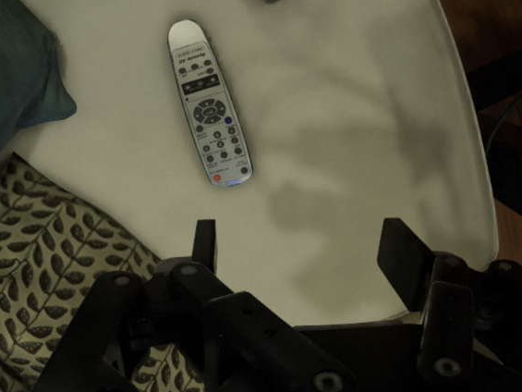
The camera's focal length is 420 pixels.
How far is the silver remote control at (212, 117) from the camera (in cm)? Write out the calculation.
True size ~ 16.7 cm
Endpoints: (180, 20), (235, 185)
Apparent size = sqrt((235 - 180)**2 + (185 - 20)**2) = 174 px
Depth = focal length * true size / apparent size = 420 * 16.7 / 174 = 40.3 cm
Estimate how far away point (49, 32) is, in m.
0.367
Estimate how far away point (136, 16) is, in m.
0.369
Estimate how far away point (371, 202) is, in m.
0.426
